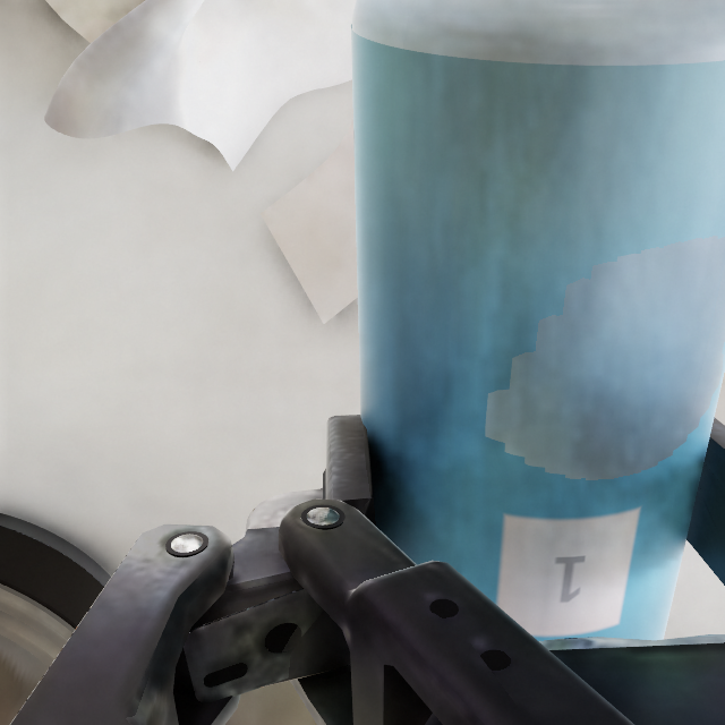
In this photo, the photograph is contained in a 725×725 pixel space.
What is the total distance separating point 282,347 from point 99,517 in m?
0.110

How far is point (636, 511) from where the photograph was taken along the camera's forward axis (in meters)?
0.131

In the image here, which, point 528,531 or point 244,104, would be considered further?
point 244,104

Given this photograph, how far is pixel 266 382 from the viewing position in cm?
31.6

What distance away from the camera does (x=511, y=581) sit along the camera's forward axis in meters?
0.136

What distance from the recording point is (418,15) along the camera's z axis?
0.103 meters

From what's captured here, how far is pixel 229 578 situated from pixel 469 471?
4.0 cm

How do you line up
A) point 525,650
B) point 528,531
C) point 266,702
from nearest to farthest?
point 525,650 → point 528,531 → point 266,702

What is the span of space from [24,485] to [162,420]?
0.066 m

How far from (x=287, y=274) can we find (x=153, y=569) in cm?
20.0

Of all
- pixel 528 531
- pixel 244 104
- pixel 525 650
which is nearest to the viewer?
pixel 525 650

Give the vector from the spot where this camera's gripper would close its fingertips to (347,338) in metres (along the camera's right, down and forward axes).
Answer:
(-0.036, -0.025, 0.138)

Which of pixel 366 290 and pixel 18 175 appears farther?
pixel 18 175

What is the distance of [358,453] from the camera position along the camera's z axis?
0.457 ft

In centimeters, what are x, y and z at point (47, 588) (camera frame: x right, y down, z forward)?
(-11.9, 8.5, 31.6)

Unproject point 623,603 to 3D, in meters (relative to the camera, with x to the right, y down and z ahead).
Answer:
(0.044, 0.040, 0.142)

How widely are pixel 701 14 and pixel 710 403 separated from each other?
61 mm

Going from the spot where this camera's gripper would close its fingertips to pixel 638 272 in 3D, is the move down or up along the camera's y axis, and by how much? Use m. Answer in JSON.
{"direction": "up", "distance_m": 0.027}

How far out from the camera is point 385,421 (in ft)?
0.454

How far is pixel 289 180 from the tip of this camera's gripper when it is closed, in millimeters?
147

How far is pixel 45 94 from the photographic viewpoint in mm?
270

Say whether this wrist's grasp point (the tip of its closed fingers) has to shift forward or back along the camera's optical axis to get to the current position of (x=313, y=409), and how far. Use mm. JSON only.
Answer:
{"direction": "forward", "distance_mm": 152}

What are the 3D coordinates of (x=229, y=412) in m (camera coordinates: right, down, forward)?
(-0.051, 0.019, 0.322)

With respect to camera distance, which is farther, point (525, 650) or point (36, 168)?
point (36, 168)

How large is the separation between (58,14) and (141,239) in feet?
0.245

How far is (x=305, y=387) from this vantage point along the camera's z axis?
31.6 centimetres

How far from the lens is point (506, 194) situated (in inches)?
4.15
